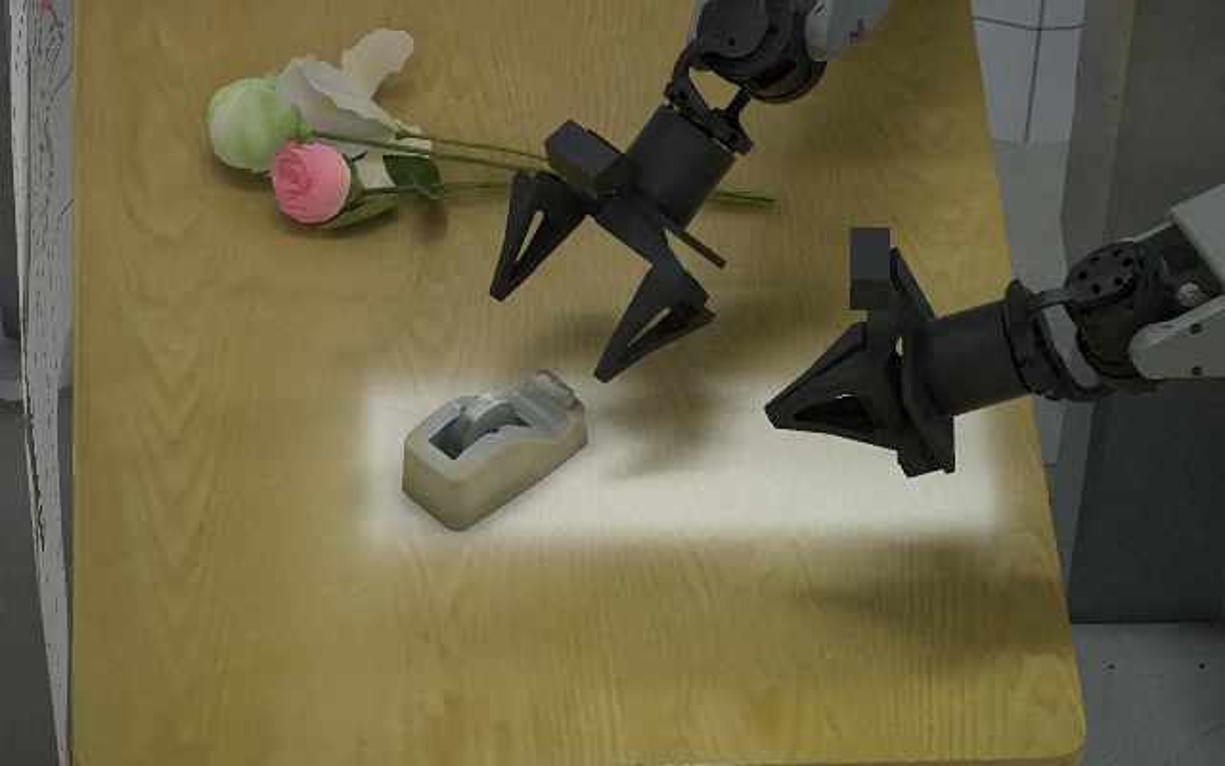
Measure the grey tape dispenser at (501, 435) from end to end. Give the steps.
Physical size ≈ 12.0 cm
Edge pixels: (410, 497), (573, 388)
Size in pixels = √((573 − 410)² + (497 − 388)²) = 196 px
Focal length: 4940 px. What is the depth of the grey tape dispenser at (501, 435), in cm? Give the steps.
Depth = focal length × physical size / size in pixels = 4940 × 12.0 / 196 = 302.4 cm
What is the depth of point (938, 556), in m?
2.965
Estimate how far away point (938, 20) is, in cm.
329.9
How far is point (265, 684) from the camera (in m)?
2.881
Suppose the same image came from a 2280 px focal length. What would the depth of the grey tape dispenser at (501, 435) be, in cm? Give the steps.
Depth = focal length × physical size / size in pixels = 2280 × 12.0 / 196 = 139.6 cm
